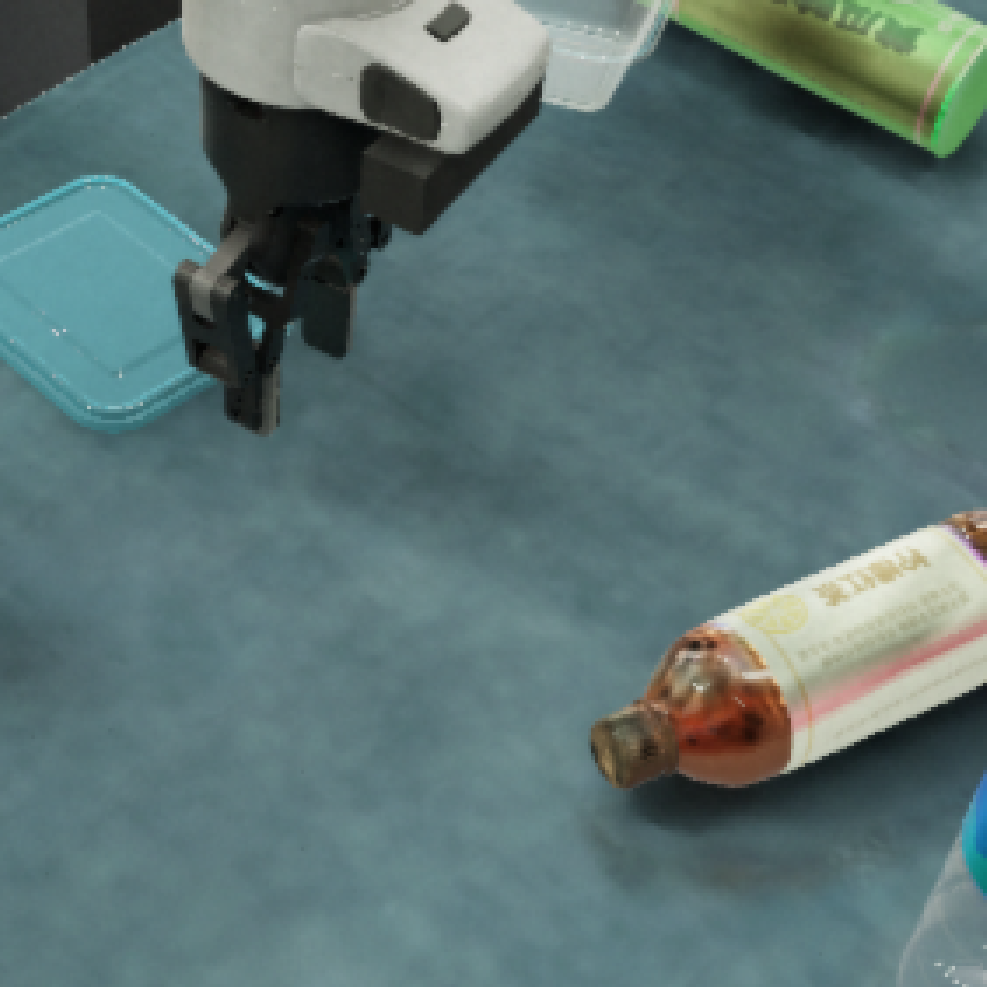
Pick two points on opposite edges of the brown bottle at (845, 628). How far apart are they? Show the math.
Actual span ~ 6.3 cm
Edge pixels: (821, 574), (888, 724)
Apparent span = sqrt((888 - 821)**2 + (724 - 574)**2) = 164 px
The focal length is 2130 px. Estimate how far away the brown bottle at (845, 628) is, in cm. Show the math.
Distance from the camera = focal length * actual span / apparent span = 2130 * 6.3 / 164 = 81.8 cm
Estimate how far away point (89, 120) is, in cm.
106.2
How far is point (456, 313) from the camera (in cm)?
99.1
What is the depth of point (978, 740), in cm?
85.0
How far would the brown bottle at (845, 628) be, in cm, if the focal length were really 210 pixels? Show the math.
Distance from the camera = focal length * actual span / apparent span = 210 * 6.3 / 164 = 8.1 cm
